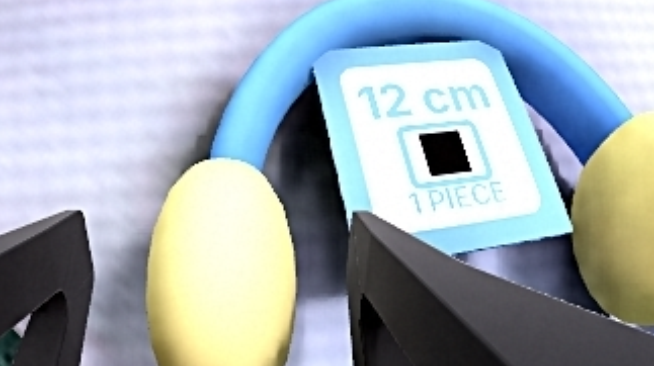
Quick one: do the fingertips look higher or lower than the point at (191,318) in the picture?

Higher

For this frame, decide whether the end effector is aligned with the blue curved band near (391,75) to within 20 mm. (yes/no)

No

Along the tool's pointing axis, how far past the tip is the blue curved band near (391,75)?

31 mm

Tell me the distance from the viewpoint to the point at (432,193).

102 mm

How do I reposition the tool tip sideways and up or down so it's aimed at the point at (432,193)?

Right: 37 mm; up: 5 mm

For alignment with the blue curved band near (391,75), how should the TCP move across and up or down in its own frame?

Right: 33 mm; up: 19 mm

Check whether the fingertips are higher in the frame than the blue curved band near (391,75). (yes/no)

No

